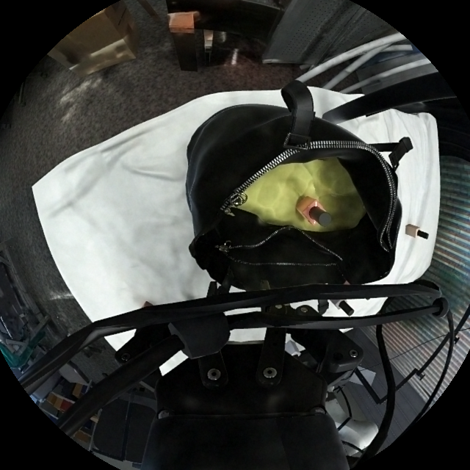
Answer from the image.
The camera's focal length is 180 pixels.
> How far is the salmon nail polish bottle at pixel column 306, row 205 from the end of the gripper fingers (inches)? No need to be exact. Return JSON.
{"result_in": 6}
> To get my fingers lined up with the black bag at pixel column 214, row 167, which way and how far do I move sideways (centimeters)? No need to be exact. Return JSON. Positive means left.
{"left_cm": 2}
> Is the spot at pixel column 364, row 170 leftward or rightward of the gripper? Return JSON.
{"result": "right"}
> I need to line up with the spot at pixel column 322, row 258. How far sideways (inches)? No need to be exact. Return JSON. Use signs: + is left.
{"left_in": -5}
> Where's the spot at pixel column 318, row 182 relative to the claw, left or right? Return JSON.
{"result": "right"}
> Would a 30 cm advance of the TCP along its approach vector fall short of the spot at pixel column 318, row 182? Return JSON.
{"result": false}
